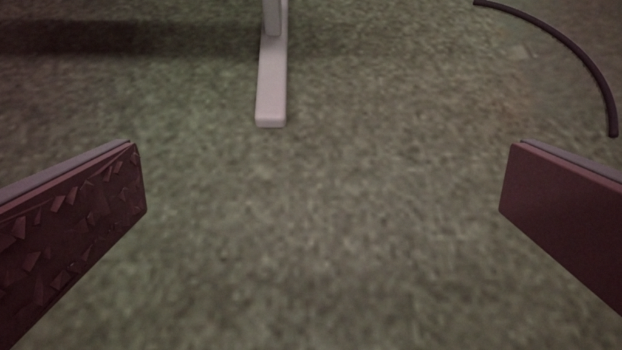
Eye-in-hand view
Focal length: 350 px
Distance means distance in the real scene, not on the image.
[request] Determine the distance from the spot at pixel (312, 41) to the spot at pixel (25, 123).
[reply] About 51.8 centimetres.
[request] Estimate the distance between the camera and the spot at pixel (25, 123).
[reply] Estimated at 58.0 centimetres.
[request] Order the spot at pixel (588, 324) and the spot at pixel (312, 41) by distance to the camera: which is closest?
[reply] The spot at pixel (588, 324) is the nearer one.
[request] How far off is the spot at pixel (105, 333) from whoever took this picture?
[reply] I'd say 42.7 centimetres.
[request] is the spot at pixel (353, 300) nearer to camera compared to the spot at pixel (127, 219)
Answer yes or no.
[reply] no
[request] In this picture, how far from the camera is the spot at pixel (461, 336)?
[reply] Approximately 43.4 centimetres.
